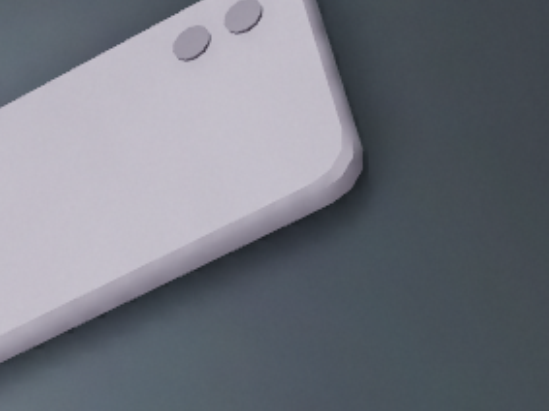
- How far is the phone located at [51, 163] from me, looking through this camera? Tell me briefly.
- Close to 425 mm.
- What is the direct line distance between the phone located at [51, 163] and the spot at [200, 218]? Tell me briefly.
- Straight line: 51 mm.
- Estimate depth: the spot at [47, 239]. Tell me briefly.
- The spot at [47, 239] sits about 411 mm away.
